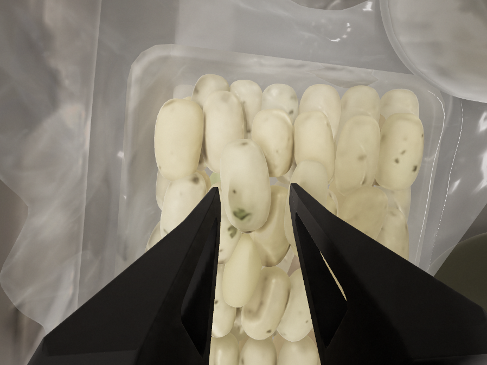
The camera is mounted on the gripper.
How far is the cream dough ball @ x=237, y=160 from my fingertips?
About 2.2 cm.
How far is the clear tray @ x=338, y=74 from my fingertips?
About 12.3 cm.
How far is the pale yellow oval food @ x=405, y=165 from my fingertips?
About 11.5 cm.
